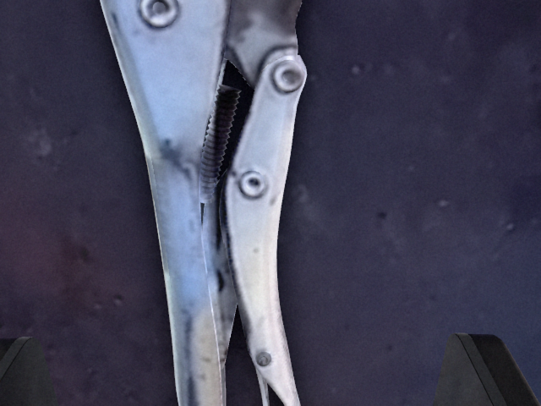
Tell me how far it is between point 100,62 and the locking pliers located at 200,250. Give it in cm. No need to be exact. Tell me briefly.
From point 100,62 to the locking pliers located at 200,250 it is 6 centimeters.

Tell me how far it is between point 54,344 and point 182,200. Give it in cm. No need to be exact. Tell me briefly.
From point 54,344 to point 182,200 it is 8 centimeters.

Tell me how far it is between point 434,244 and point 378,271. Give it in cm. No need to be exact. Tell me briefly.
From point 434,244 to point 378,271 it is 2 centimeters.

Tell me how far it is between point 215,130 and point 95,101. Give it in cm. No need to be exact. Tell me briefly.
From point 215,130 to point 95,101 it is 4 centimeters.

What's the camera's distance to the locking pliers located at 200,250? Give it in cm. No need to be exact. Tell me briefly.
In camera coordinates, the locking pliers located at 200,250 has a depth of 14 centimeters.

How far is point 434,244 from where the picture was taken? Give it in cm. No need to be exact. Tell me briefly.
From where the picture was taken, point 434,244 is about 16 centimeters away.

